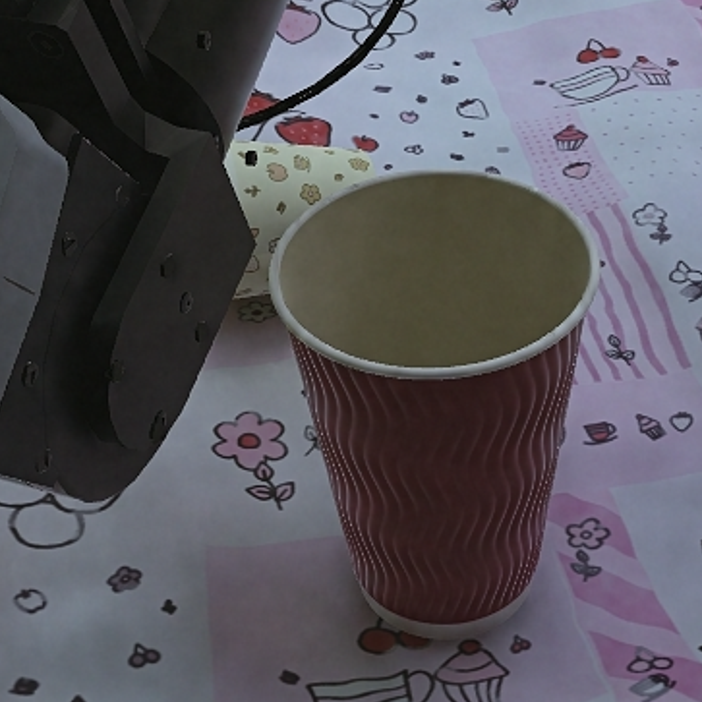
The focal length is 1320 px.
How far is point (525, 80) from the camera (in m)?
0.674
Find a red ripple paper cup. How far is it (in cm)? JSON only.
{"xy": [426, 260], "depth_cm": 40.3}
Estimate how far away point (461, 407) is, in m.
0.335
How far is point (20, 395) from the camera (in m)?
0.208
